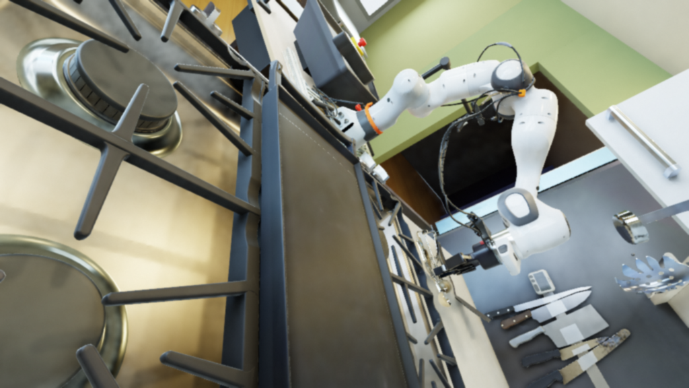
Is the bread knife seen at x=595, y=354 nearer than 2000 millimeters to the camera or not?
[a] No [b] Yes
[b]
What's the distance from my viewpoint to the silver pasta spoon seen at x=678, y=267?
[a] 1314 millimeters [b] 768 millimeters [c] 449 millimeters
[c]
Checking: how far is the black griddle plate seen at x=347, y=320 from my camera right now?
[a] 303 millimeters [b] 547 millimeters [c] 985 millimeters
[a]
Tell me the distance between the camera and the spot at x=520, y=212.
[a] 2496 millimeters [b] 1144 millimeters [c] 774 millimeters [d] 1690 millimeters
[c]
